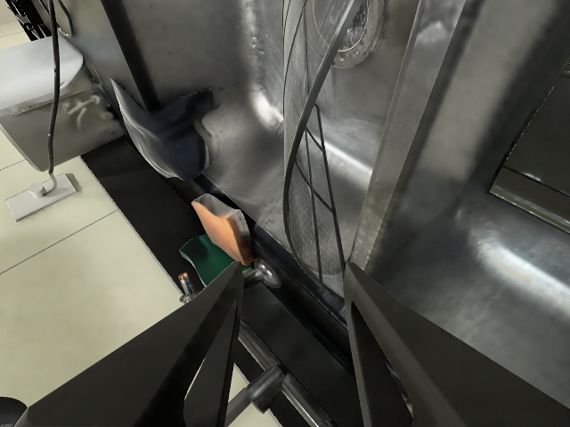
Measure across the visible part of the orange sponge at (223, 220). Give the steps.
Real size ≈ 11.0 cm
Edges: (209, 193), (246, 265)
Size in the image = √((246 − 209)² + (265 − 193)²) = 81 px
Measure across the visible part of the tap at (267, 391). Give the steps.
Real size ≈ 4.5 cm
Edges: (253, 404), (290, 371)
Size in the image = √((290 − 253)² + (404 − 371)²) = 50 px
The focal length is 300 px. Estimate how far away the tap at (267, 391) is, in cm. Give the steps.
Distance from the camera = focal length × real size ÷ size in the image = 300 × 4.5 ÷ 50 = 27.0 cm
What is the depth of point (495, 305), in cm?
31.1
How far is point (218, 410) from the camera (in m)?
0.09
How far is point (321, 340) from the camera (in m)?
0.39
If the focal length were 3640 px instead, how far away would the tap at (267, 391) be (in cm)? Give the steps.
Distance from the camera = focal length × real size ÷ size in the image = 3640 × 4.5 ÷ 50 = 327.6 cm
